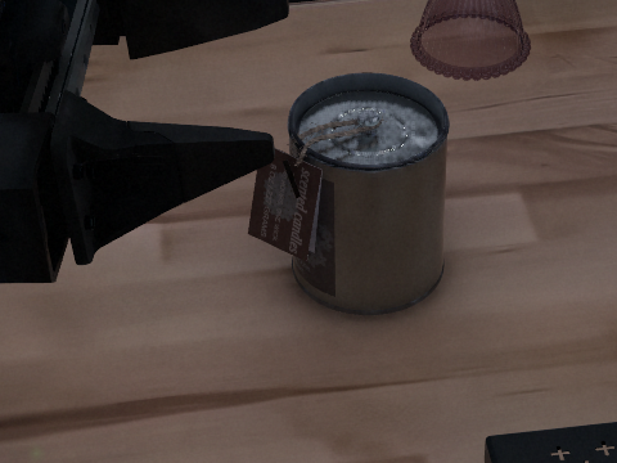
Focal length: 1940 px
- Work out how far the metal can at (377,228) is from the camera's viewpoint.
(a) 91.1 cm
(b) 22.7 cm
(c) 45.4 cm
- a
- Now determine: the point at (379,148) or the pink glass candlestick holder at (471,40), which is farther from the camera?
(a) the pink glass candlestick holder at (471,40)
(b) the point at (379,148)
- a
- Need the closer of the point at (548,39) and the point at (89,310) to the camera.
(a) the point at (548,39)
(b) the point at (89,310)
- b
